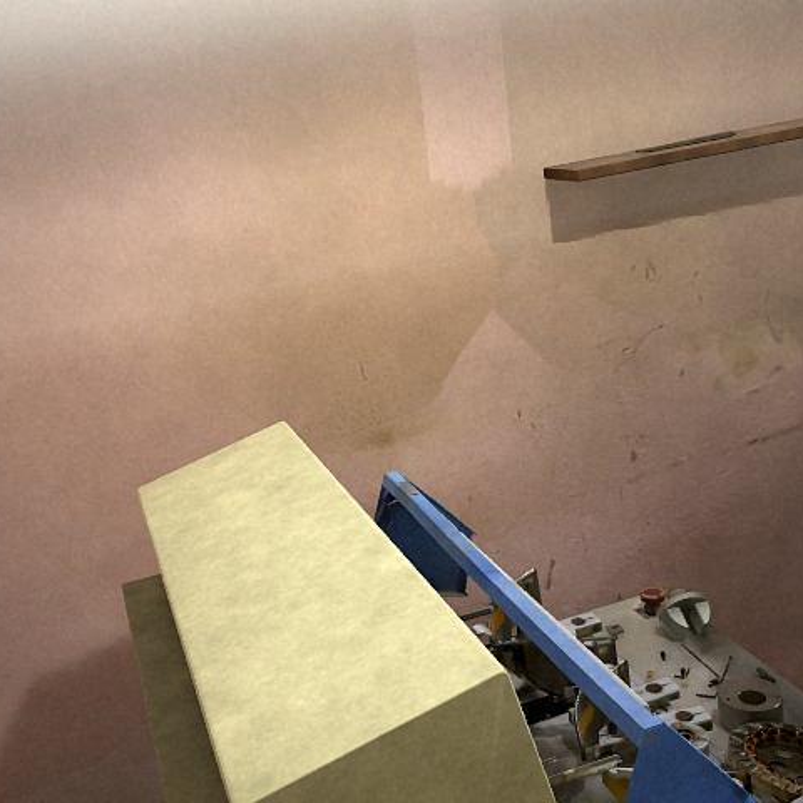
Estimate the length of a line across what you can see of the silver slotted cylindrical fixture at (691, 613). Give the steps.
True size: about 7.8 cm
Edges: (657, 613), (710, 613)
Apparent size = 710 - 657 = 53 px
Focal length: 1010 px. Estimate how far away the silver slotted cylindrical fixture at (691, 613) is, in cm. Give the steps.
Depth = focal length * true size / apparent size = 1010 * 7.8 / 53 = 148.6 cm
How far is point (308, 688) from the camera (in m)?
0.87
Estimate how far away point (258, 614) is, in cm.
101.4
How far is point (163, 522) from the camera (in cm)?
131.2
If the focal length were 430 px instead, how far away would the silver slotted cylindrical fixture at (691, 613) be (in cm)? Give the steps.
Depth = focal length * true size / apparent size = 430 * 7.8 / 53 = 63.3 cm
